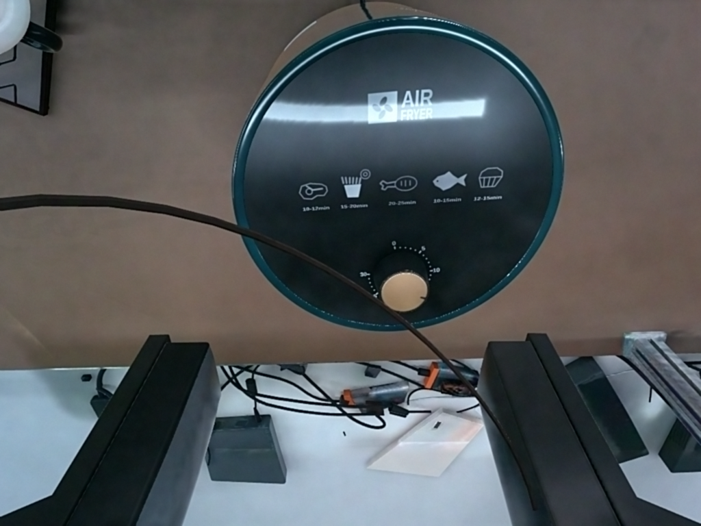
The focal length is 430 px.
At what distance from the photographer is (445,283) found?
31.3 centimetres

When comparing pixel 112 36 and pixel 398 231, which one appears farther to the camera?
pixel 112 36

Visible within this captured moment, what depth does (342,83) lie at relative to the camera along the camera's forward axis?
0.241 metres

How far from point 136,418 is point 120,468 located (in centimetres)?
1.1

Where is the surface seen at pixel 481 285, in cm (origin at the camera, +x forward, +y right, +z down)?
(31.5, 9.6, 1.7)

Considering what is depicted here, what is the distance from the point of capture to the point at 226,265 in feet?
1.971

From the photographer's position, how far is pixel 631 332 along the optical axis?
687 mm

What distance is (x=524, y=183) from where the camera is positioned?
0.903 feet

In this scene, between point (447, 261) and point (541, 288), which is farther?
point (541, 288)

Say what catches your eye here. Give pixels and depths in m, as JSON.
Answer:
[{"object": "teal air fryer", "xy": [409, 133], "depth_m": 0.256}, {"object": "flat grey box", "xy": [259, 448], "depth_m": 0.778}, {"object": "flat carton", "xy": [417, 457], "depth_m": 0.834}]

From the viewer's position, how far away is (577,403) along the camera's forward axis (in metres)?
0.088

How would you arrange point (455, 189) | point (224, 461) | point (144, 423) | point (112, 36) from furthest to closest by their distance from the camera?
1. point (224, 461)
2. point (112, 36)
3. point (455, 189)
4. point (144, 423)

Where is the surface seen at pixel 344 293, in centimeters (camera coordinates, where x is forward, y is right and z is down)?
(31.4, -0.4, 2.2)

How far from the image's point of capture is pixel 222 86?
482 millimetres

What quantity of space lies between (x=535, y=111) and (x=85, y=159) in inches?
19.97

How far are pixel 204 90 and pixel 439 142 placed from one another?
0.336m

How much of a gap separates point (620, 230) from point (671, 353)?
0.227 meters

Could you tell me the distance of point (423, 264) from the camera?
0.300 m
